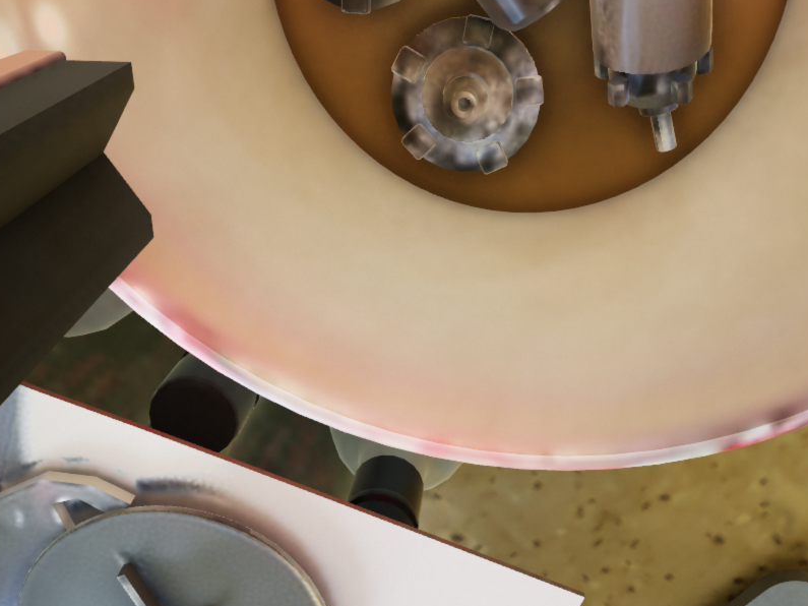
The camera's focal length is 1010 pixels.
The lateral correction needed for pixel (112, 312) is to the left.
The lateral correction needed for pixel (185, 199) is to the left.
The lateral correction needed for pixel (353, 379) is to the left.
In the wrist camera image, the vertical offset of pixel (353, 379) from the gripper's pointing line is 4.7 centimetres down.
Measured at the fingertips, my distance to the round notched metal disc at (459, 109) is 11.7 centimetres.
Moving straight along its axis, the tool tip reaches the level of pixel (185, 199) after 4.9 centimetres.
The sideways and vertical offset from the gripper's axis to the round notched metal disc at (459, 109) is 1.0 centimetres left and 2.2 centimetres down.
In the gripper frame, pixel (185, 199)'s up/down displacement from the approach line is 2.4 centimetres down.
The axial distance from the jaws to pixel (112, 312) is 29.5 centimetres.
